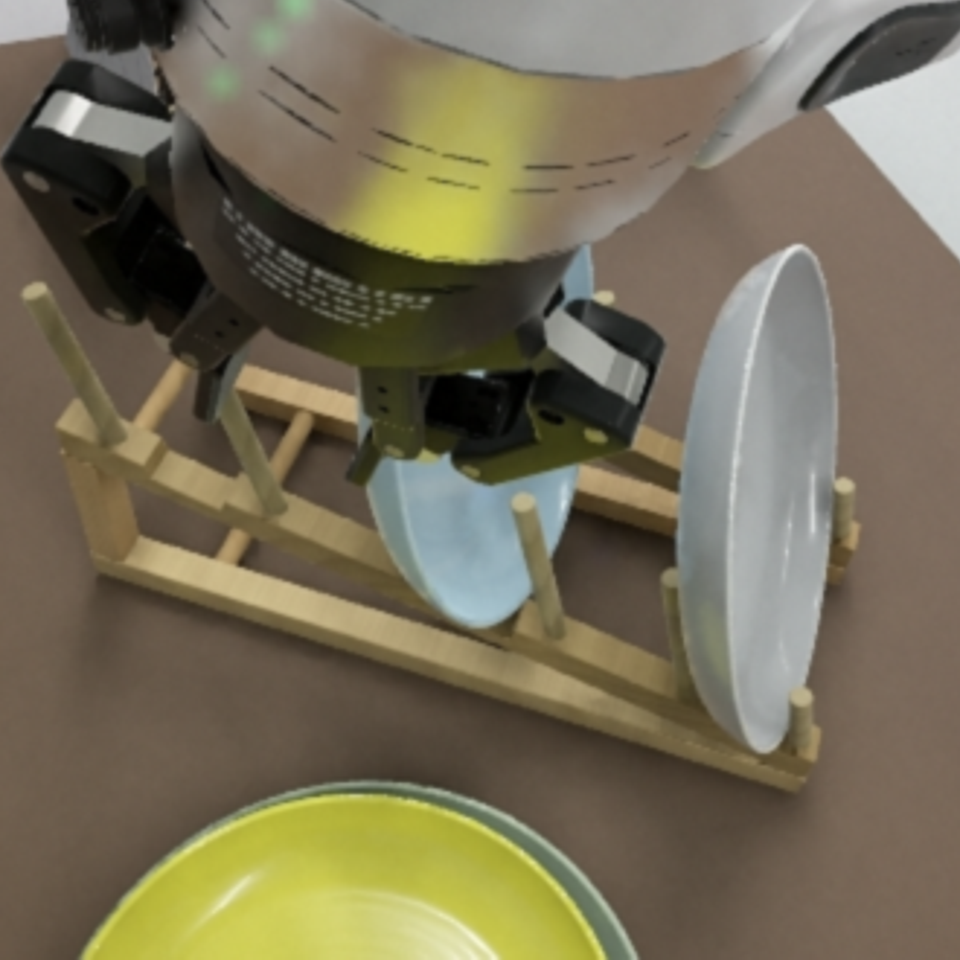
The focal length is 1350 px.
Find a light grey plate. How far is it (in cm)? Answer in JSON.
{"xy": [754, 519], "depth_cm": 52.5}
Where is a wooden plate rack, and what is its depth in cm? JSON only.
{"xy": [600, 667], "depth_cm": 49.8}
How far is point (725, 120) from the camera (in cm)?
18.2
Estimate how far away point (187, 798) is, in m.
0.501
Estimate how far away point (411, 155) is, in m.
0.160
